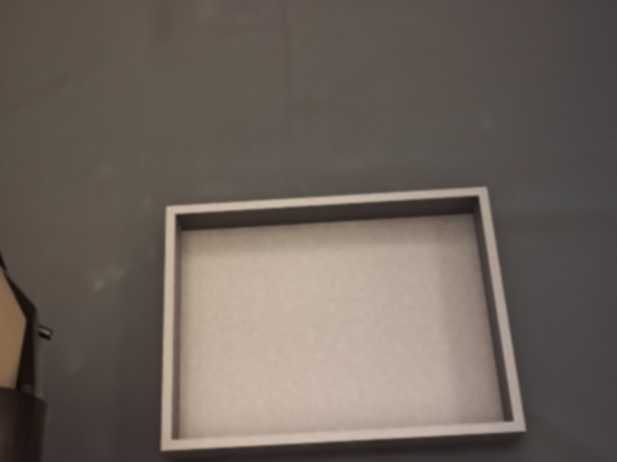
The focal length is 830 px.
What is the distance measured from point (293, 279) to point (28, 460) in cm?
42.5

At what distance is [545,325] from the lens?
709mm

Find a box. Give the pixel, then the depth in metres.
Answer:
(331, 342), 0.703 metres

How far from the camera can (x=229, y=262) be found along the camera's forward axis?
739mm

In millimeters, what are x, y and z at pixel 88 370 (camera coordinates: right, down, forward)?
(-188, 119, 703)

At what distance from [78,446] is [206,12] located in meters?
0.457

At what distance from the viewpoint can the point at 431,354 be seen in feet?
2.284

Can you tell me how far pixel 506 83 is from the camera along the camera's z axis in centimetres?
81.9

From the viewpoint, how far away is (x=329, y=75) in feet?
2.721

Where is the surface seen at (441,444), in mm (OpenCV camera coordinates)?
(106, 171, 661)

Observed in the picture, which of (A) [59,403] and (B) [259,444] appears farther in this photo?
(A) [59,403]

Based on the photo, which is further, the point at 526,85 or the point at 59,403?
the point at 526,85

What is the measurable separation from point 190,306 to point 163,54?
28.1 centimetres

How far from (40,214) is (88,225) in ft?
0.157

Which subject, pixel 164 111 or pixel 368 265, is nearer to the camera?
pixel 368 265

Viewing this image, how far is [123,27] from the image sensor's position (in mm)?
864

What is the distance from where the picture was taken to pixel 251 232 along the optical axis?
75.1 centimetres

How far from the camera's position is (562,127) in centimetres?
79.5
